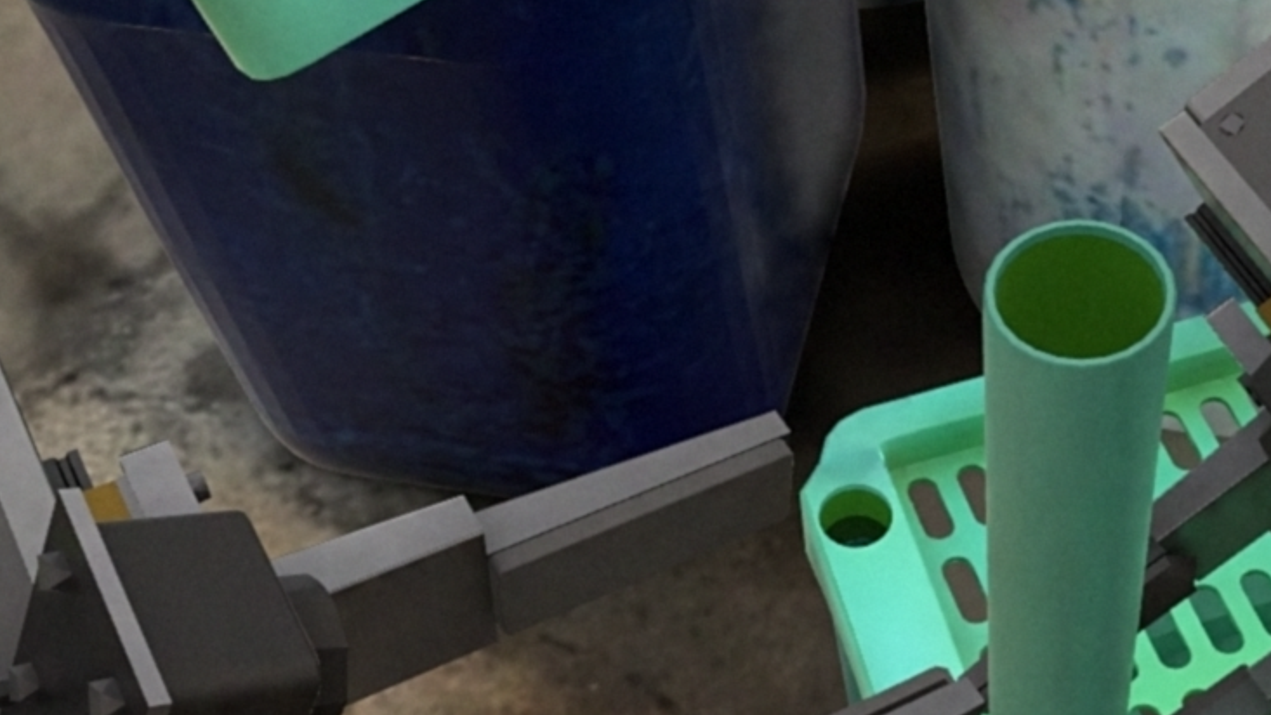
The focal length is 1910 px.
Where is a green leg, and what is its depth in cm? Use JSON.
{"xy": [1091, 405], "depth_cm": 23.1}
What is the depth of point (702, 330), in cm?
74.7
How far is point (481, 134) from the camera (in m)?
0.640
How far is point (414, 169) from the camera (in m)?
0.664
